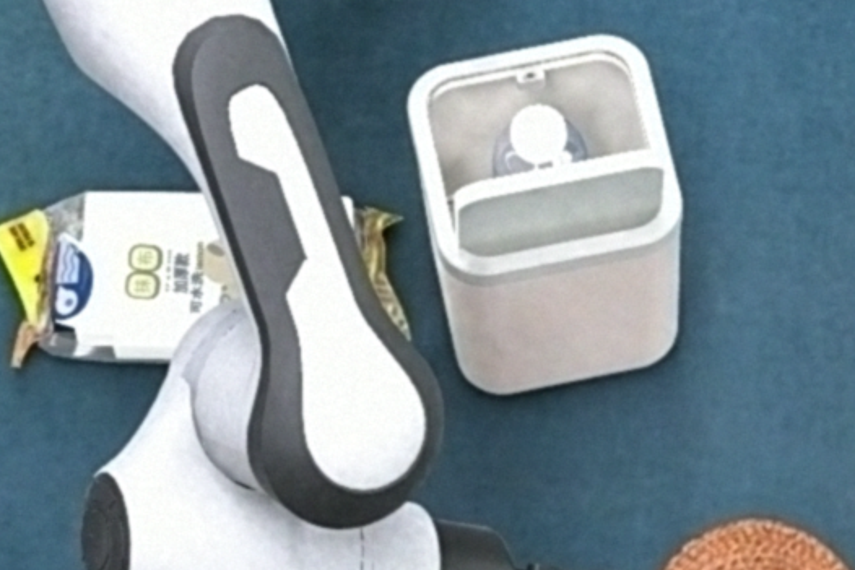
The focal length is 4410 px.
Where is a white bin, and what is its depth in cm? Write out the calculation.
Pixel: (600, 221)
Edge pixels: (522, 48), (588, 378)
Apparent size = sqrt((588 - 522)^2 + (378 - 48)^2) = 337 px
Physical size: about 20.4 cm
Depth = focal length * physical size / apparent size = 4410 * 20.4 / 337 = 267.0 cm
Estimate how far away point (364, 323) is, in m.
2.166
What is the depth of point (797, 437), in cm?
258.1
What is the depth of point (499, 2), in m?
2.741
